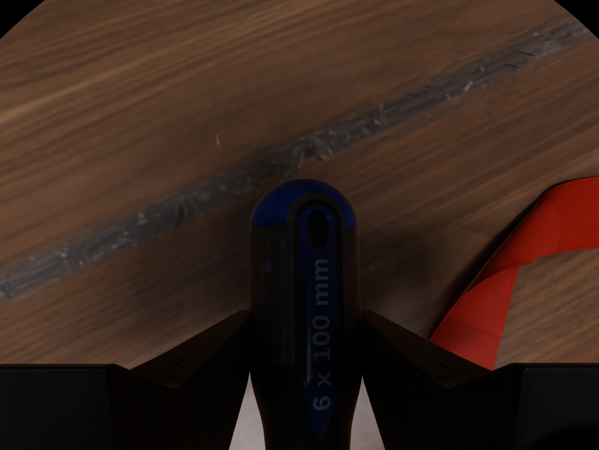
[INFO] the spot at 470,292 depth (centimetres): 19.1
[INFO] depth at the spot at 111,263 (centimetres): 19.7
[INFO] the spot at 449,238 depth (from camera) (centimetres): 20.1
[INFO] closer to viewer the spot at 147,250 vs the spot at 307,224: spot at 307,224
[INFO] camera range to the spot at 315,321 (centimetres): 9.2
